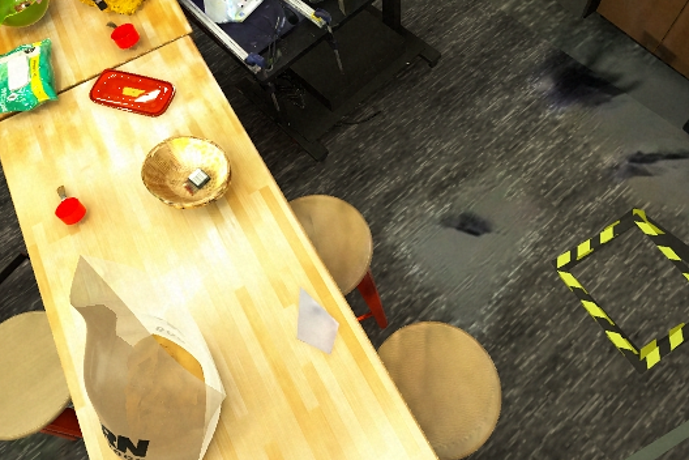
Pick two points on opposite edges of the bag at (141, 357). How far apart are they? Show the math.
True size ≈ 21.0 cm
Endpoints: (83, 381), (201, 334)
Size in the image = √((201 − 83)² + (381 − 334)²) = 127 px
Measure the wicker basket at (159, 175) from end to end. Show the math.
True size ≈ 21.4 cm
Endpoints: (140, 170), (229, 170)
Size in the image = 229 − 140 = 89 px
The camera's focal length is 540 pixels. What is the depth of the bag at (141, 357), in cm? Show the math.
Depth = focal length × true size / size in the image = 540 × 21.0 / 127 = 89.3 cm
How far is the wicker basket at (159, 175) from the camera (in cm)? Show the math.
Depth = focal length × true size / size in the image = 540 × 21.4 / 89 = 129.8 cm
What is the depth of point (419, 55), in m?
2.62
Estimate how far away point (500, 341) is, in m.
2.05
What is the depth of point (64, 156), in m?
1.43
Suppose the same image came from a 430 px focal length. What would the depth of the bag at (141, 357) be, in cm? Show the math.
Depth = focal length × true size / size in the image = 430 × 21.0 / 127 = 71.1 cm
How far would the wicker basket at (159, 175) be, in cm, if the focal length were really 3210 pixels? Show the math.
Depth = focal length × true size / size in the image = 3210 × 21.4 / 89 = 771.8 cm
